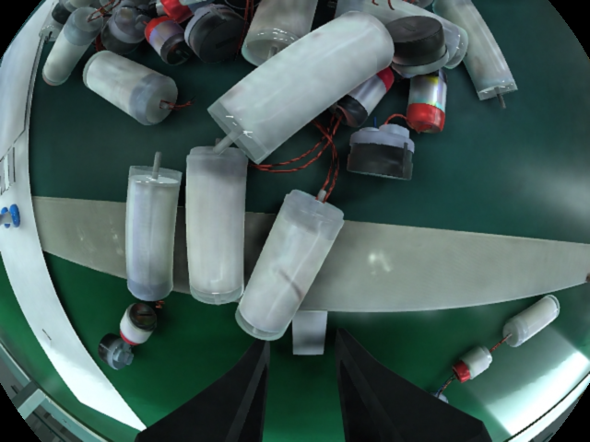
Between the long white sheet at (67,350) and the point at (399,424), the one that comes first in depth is the point at (399,424).
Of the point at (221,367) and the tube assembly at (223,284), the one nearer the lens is the tube assembly at (223,284).
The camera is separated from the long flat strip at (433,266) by 8.9 cm.
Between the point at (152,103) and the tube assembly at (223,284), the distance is 6.9 cm.
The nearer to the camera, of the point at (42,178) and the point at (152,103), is the point at (152,103).
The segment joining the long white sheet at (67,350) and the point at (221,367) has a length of 18.3 cm.
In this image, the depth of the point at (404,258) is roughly 8.9 cm.
